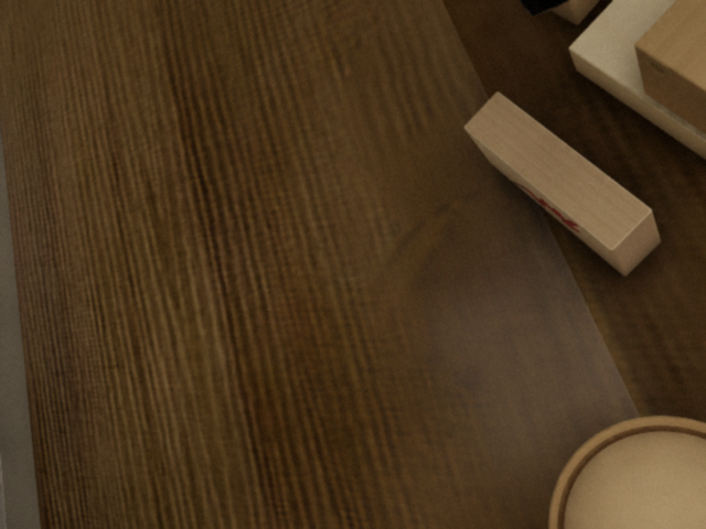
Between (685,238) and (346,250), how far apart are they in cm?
11.3

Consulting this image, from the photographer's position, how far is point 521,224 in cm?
23.5

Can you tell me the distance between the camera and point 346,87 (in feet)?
0.924

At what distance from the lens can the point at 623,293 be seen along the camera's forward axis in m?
0.215

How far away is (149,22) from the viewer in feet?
1.136

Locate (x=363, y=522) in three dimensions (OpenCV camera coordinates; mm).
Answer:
(3, 84, 233)

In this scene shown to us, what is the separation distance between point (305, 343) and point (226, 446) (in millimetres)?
49

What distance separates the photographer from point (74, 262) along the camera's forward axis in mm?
327

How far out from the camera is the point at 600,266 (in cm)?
22.0

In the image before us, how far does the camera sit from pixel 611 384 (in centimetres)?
21.0

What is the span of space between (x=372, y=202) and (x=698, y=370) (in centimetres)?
12.1

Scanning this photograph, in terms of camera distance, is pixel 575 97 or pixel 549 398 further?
pixel 575 97

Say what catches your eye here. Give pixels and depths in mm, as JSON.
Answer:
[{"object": "wooden block", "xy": [617, 208], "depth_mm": 192}]

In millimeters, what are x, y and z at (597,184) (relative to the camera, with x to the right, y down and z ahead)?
(67, -22, 196)

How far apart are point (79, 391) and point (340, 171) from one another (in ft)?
0.482

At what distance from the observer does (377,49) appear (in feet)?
0.918

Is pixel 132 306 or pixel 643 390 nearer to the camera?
pixel 643 390

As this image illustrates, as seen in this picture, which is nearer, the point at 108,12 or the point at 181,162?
the point at 181,162
